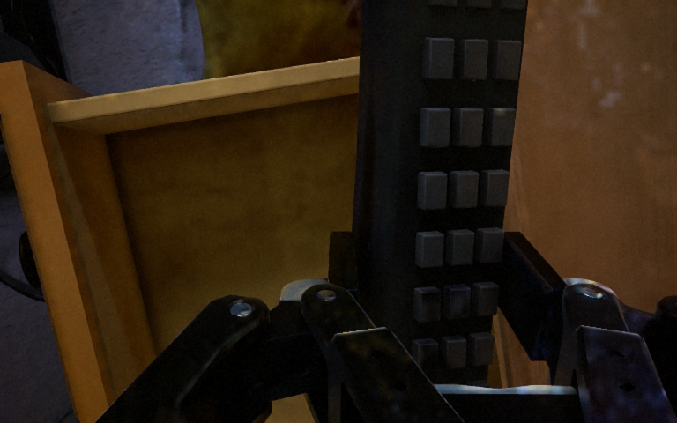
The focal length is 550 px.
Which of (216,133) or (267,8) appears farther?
(267,8)

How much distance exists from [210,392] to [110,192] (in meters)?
0.256

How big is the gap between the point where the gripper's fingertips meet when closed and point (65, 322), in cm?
15.5

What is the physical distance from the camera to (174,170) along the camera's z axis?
13.85 inches

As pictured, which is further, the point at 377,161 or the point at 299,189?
the point at 299,189

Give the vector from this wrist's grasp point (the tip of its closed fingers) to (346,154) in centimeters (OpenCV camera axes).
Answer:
(-2.0, -5.4, 20.5)

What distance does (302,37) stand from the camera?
1.547 ft

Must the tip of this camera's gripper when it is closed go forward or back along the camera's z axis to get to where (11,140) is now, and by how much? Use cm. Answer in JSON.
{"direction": "forward", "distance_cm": 4.7}

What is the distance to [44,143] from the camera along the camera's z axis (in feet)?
0.730

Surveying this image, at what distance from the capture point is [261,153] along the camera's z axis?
1.190 feet

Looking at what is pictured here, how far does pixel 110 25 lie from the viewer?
891 mm

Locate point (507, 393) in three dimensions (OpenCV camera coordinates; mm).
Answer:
(30, 32, 96)

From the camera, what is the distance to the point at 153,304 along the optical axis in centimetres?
35.7

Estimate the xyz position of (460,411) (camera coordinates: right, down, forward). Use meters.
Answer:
(0.020, 0.033, 0.091)

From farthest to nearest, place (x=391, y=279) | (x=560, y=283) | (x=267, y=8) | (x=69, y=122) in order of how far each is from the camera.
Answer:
(x=267, y=8), (x=69, y=122), (x=391, y=279), (x=560, y=283)

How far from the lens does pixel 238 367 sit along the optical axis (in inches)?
4.59

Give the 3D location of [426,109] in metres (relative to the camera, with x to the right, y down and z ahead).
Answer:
(0.022, -0.026, 0.138)

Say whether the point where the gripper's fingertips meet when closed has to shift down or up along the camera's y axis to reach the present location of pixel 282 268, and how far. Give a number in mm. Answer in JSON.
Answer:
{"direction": "down", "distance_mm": 24}

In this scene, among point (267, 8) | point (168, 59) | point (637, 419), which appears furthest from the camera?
point (168, 59)

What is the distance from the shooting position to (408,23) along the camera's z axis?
0.132 metres

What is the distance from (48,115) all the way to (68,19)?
30.10 inches

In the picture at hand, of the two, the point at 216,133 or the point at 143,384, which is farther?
the point at 216,133

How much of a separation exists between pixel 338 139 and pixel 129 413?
0.985ft

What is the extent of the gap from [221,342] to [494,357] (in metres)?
0.352

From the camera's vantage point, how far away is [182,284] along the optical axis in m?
0.360

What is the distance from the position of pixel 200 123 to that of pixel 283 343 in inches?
10.35

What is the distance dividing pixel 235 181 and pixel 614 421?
0.306 meters
